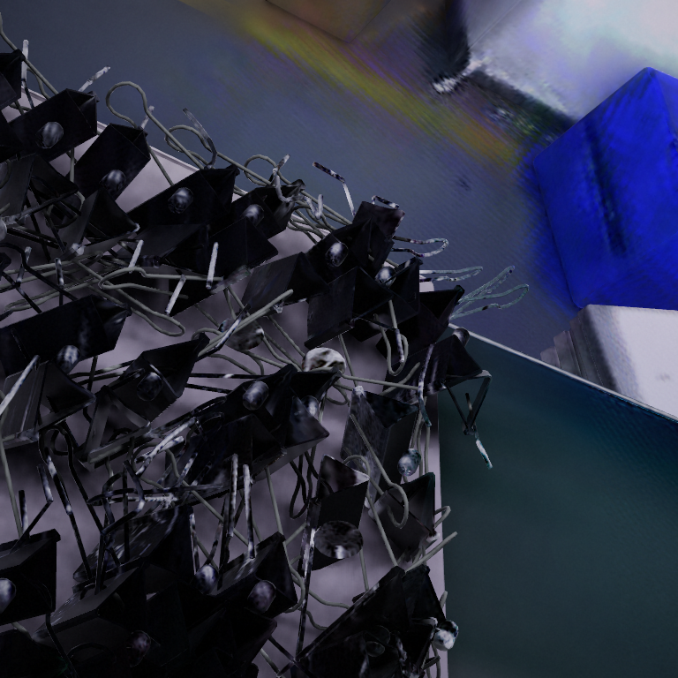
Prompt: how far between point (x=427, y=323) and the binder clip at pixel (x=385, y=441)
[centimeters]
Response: around 8.7 centimetres

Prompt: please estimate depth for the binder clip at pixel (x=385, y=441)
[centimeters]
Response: around 66.2 centimetres

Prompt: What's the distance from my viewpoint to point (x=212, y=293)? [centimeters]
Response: around 66.1 centimetres

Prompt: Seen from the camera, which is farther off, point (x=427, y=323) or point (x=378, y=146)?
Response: point (x=378, y=146)

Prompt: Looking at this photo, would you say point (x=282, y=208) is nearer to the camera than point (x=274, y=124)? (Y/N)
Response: Y

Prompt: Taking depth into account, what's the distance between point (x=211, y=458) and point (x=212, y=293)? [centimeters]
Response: around 8.9 centimetres

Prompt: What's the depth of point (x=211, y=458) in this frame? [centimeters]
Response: around 60.9 centimetres

